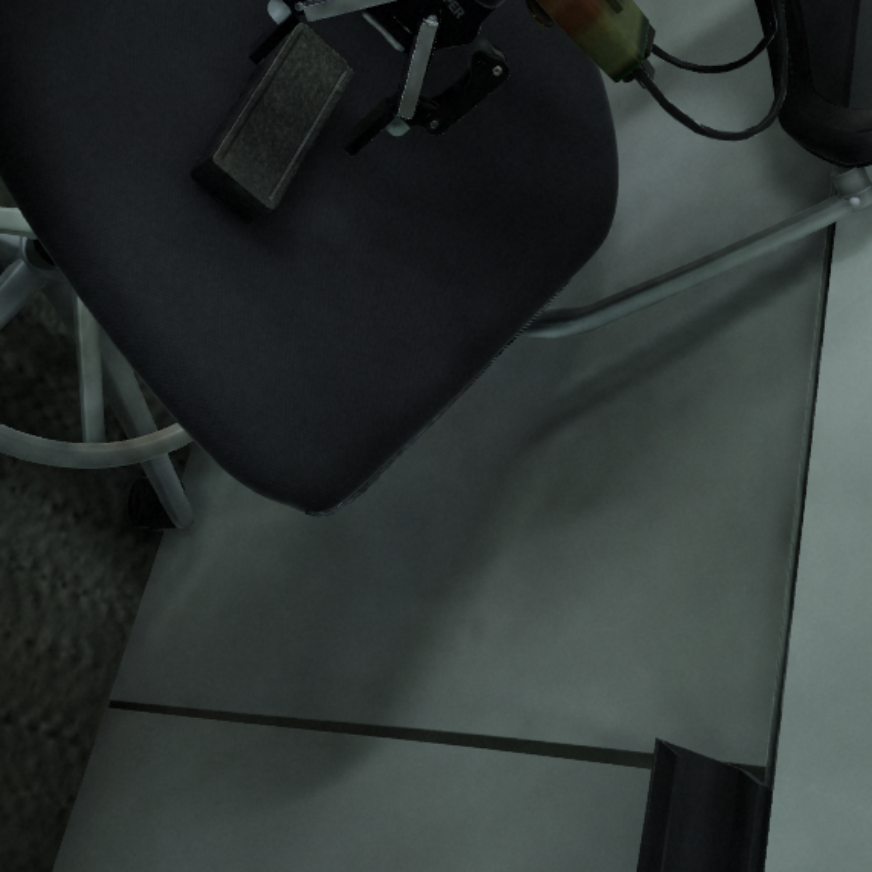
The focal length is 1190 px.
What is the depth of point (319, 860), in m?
0.976
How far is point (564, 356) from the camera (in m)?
1.007
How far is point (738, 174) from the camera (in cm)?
93.2
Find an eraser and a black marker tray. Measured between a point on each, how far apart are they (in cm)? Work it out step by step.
Eraser: at (229, 167), depth ~ 69.3 cm
Black marker tray: at (692, 849), depth ~ 66.2 cm
Difference across the image ~ 46.6 cm
Depth difference = 69.3 - 66.2 = 3.1 cm
Total distance = sqrt(difference across the image**2 + depth difference**2) = sqrt(46.6**2 + 3.1**2) = 46.7 cm
